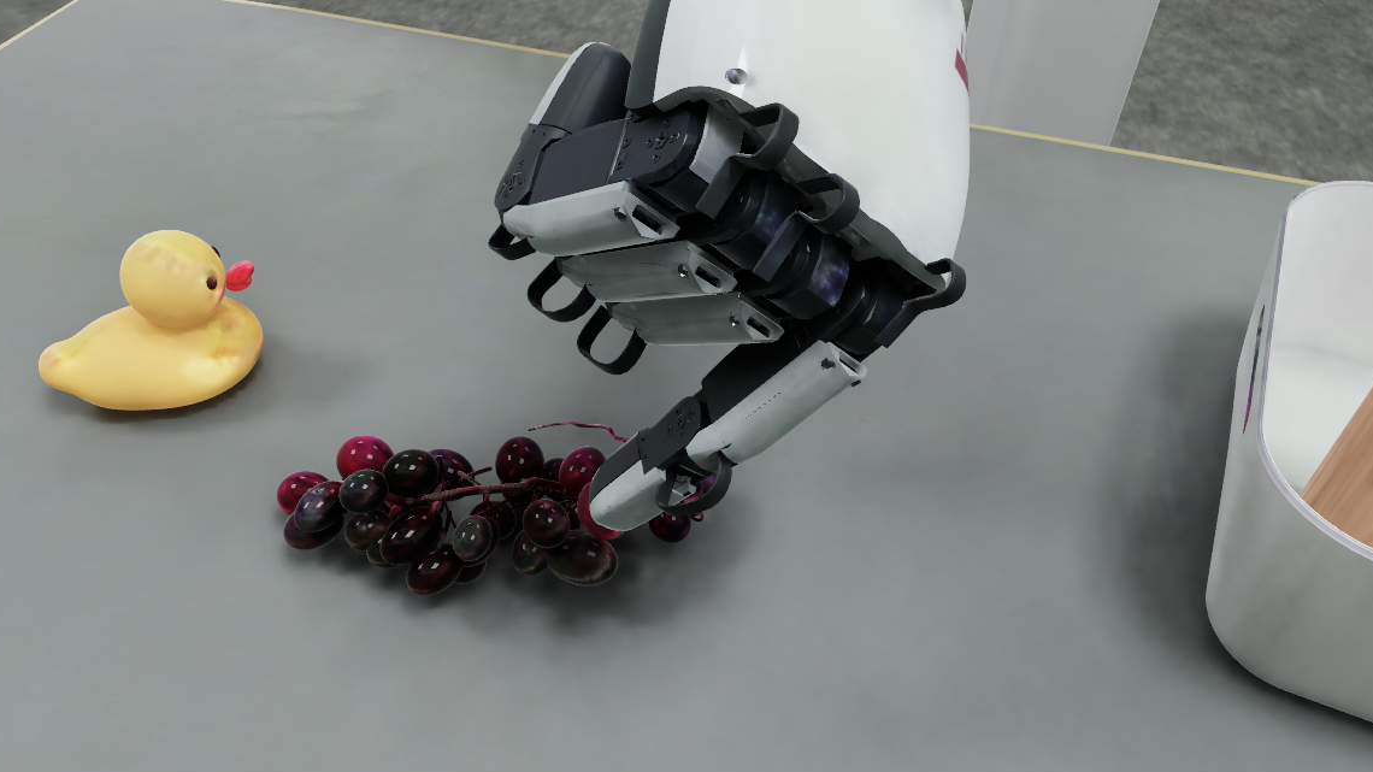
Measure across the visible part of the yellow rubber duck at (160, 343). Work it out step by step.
Physical size: about 7.5 cm
Endpoints: (108, 408), (224, 267)
Apparent size = sqrt((224 - 108)^2 + (408 - 267)^2) = 183 px
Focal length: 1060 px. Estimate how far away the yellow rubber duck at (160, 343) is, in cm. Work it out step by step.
Distance from the camera = focal length * physical size / apparent size = 1060 * 7.5 / 183 = 43.4 cm
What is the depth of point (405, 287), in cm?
51.7
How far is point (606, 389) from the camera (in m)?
0.474
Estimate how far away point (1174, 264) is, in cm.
55.3
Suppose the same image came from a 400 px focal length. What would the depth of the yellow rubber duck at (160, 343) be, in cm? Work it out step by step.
Distance from the camera = focal length * physical size / apparent size = 400 * 7.5 / 183 = 16.4 cm
